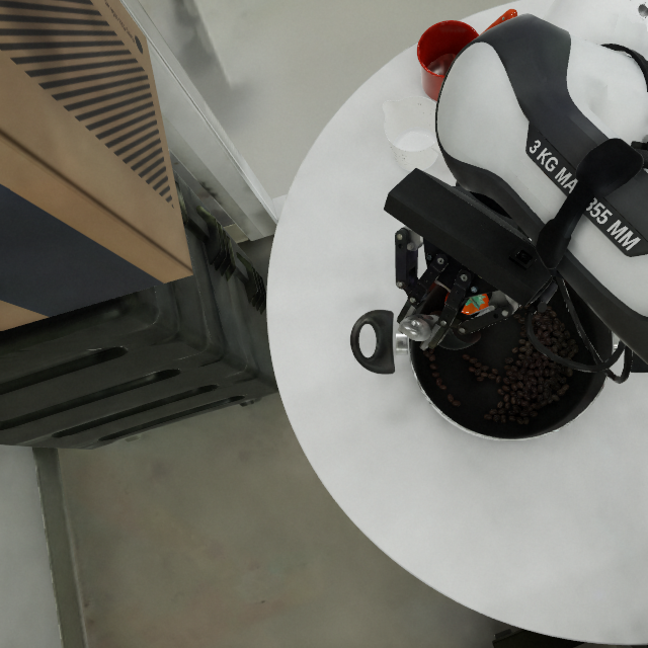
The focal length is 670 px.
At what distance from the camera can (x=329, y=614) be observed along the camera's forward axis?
158.9 centimetres

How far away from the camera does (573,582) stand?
846 mm

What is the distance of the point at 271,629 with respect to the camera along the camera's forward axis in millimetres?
1605

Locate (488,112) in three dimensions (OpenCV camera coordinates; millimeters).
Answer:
(89, -114, 359)

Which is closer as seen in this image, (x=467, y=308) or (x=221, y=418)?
(x=467, y=308)

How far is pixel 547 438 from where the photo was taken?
0.883 m

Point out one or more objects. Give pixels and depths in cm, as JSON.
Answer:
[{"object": "black pot", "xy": [457, 382], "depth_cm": 91.5}]

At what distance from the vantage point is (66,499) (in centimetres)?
175.2

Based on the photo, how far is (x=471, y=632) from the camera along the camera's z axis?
5.018 ft

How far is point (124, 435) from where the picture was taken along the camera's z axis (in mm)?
1605

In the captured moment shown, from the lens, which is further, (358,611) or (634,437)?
(358,611)

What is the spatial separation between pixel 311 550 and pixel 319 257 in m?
0.911

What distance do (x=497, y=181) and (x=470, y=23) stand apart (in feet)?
2.521

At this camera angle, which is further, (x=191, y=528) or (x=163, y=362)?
(x=191, y=528)

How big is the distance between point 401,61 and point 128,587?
1.398 metres

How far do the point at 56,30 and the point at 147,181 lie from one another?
174 millimetres

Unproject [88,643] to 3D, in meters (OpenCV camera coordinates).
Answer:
(-0.591, 0.802, 1.673)

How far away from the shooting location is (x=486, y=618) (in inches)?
60.22
